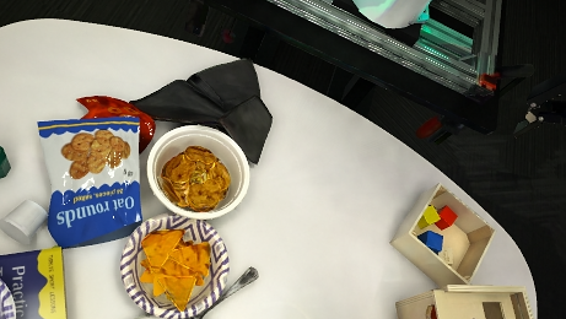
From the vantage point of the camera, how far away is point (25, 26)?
31.05 inches

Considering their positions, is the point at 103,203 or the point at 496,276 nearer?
the point at 103,203

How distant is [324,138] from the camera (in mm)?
887

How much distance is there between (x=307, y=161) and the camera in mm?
852

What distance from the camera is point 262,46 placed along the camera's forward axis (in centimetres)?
179.0

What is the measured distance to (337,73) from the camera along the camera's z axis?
1850 mm

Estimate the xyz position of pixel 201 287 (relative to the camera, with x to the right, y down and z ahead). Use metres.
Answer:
(-0.119, 0.189, 0.689)

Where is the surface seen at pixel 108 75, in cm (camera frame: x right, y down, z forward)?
(-29.6, -14.3, 79.9)

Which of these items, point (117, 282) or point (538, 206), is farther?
point (538, 206)

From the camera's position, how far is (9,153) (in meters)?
0.69

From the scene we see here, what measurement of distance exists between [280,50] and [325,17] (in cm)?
111.6

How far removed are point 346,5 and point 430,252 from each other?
451 mm

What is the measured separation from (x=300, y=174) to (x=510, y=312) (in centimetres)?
38.6

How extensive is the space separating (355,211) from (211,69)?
1.192 feet

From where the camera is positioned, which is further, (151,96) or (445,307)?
(151,96)

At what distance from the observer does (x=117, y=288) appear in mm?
654

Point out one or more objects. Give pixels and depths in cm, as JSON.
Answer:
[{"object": "black cloth", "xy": [246, 112], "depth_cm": 79.8}, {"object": "blue snack bag", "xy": [81, 162], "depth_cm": 65.9}, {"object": "wooden open box", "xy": [480, 233], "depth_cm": 85.6}, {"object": "corn chip", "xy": [156, 255], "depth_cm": 66.6}, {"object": "white bowl", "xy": [233, 158], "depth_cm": 75.1}]

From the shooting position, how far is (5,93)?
2.383 feet
